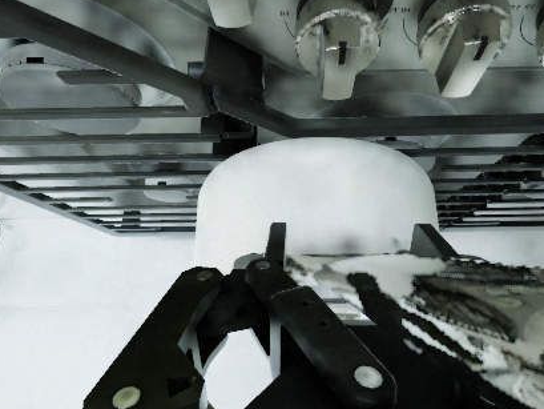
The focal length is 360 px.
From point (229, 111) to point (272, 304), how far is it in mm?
151

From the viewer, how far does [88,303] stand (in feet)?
2.041

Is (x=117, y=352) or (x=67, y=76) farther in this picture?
(x=117, y=352)

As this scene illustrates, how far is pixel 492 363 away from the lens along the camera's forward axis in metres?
0.026

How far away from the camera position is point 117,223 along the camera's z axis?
50.7 cm

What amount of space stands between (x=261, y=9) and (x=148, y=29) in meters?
0.099

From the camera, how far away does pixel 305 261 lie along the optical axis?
188mm

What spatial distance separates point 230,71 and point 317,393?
0.179 metres

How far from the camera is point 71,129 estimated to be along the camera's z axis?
30.8cm

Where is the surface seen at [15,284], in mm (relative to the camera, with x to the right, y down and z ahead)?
(-438, 139, 641)

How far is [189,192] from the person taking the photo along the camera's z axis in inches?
18.43

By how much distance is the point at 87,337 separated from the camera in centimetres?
63.1

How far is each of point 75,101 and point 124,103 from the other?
1.28 inches

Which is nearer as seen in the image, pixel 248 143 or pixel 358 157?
pixel 358 157

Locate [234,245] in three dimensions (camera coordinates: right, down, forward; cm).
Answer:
(-2.3, 2.6, 22.7)

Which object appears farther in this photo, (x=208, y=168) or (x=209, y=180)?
(x=208, y=168)

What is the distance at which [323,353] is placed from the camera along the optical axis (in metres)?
0.078
